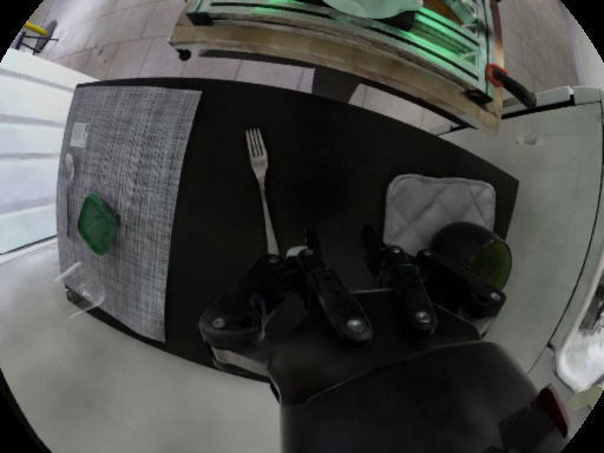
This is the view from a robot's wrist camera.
> What distance is the spot at pixel (94, 117) from the camera at in inches? Reply in plain English.
Roughly 11.1 inches from the viewpoint.
> What distance is the silver fork at (261, 165) from the camera at in inches? Reply in plain English.
Roughly 12.0 inches from the viewpoint.
> What distance is the silver spoon at (71, 174) from the camera at in inches? Reply in plain English.
Roughly 11.8 inches from the viewpoint.
> What distance is the glass cup at (78, 296) from the camera at in inches? Reply in plain English.
Roughly 9.9 inches from the viewpoint.
> What distance is the spot at pixel (328, 221) from the camera at in inches? Reply in plain English.
Roughly 12.7 inches from the viewpoint.
> What distance is the spot at pixel (243, 325) from the camera at in inches? Reply in plain English.
Roughly 3.2 inches from the viewpoint.
> Is the spot at pixel (444, 126) in excess of 10 inches from the lens? Answer yes or no.
Yes
